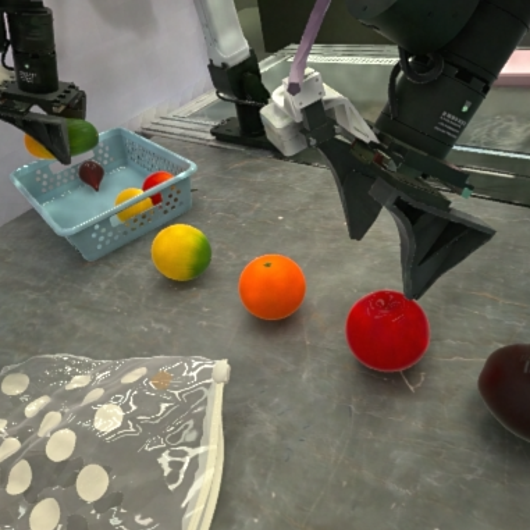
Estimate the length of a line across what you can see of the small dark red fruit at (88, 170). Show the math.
True size ≈ 4.9 cm
Opposite edges: (79, 165), (102, 180)
Apparent size = √((102 - 79)² + (180 - 165)²) = 27 px
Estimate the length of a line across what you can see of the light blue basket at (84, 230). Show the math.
True size ≈ 23.3 cm
Opposite edges: (46, 220), (172, 152)
Apparent size = √((172 - 46)² + (220 - 152)²) = 143 px
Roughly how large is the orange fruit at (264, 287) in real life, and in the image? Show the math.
True size ≈ 7.3 cm
Opposite edges: (239, 287), (306, 287)
Apparent size = 306 - 239 = 67 px
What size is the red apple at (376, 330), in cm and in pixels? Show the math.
True size ≈ 7.6 cm
Opposite edges: (345, 330), (429, 330)
Apparent size = 429 - 345 = 84 px
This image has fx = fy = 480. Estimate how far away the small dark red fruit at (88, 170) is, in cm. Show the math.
Distance = focal length × true size / apparent size = 480 × 4.9 / 27 = 87.1 cm
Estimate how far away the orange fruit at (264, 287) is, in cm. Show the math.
Distance = focal length × true size / apparent size = 480 × 7.3 / 67 = 52.3 cm
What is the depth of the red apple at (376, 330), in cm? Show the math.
Distance = focal length × true size / apparent size = 480 × 7.6 / 84 = 43.4 cm
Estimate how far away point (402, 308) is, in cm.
44.4
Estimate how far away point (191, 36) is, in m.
1.18
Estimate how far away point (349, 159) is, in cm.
40.9
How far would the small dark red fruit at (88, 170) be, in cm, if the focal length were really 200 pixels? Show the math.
Distance = focal length × true size / apparent size = 200 × 4.9 / 27 = 36.3 cm
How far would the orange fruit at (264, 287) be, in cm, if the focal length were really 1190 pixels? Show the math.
Distance = focal length × true size / apparent size = 1190 × 7.3 / 67 = 129.7 cm
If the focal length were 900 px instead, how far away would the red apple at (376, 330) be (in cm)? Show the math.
Distance = focal length × true size / apparent size = 900 × 7.6 / 84 = 81.4 cm
